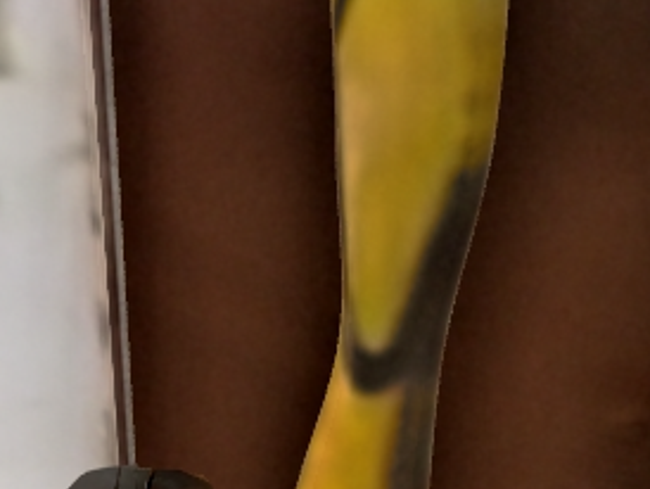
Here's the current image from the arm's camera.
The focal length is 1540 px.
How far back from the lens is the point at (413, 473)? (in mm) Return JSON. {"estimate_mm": 122}
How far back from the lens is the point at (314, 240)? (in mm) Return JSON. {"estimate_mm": 124}
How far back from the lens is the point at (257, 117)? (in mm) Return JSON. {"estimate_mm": 118}
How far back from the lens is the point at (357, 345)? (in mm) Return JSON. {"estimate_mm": 116}
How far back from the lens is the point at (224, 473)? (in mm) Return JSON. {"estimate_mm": 135}
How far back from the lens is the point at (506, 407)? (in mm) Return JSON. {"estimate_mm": 132}
